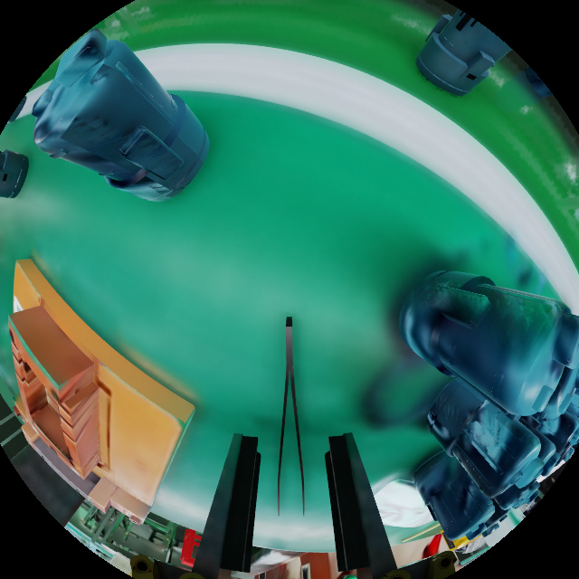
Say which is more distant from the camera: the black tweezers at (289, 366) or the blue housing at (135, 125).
black tweezers

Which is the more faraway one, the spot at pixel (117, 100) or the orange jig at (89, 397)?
orange jig at (89, 397)

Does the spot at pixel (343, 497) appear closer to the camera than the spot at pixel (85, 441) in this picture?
Yes.

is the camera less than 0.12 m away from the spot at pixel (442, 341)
Yes.

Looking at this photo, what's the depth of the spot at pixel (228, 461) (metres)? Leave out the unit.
0.077

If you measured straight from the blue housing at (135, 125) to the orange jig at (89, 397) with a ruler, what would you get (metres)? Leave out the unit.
0.135

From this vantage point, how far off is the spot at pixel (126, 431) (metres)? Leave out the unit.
0.096

